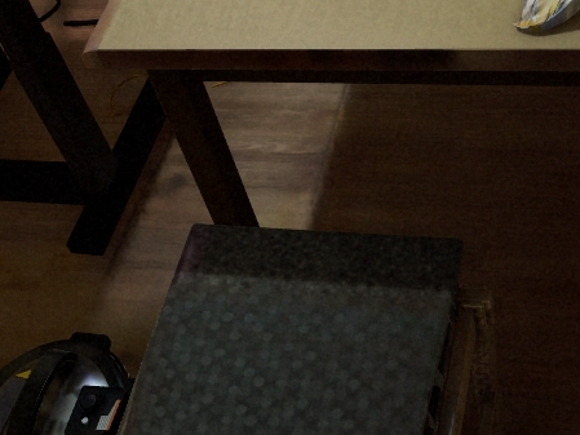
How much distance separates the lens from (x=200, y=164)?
4.940 feet

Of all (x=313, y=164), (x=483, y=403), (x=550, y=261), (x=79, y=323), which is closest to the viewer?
(x=483, y=403)

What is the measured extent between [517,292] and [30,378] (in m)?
0.86

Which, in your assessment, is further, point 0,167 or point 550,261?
point 0,167

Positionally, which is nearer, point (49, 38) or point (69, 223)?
point (49, 38)

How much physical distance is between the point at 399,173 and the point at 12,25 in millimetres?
803

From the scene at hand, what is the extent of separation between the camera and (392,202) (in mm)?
2049

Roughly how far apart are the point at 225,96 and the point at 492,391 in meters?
1.08

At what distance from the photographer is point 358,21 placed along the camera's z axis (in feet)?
4.06

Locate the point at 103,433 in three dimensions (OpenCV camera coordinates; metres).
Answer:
(-0.281, 0.325, 1.557)

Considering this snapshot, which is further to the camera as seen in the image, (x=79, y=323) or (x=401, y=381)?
(x=79, y=323)

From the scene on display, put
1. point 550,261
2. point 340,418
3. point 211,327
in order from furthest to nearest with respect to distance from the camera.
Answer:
point 550,261, point 211,327, point 340,418

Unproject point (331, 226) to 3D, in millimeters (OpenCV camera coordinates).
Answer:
(82, 18, 2043)

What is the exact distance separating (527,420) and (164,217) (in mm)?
869

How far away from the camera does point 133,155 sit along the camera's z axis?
2.17m

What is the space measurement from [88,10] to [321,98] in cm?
76.2

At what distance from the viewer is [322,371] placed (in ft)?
4.18

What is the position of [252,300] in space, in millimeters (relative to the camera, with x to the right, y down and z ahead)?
(-50, 109, 1367)

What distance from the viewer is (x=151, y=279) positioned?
6.757 feet

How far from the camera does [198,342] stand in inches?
52.87

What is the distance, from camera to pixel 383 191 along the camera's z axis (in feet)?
6.79

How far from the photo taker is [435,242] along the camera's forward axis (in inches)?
53.59

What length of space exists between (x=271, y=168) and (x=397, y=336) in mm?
948
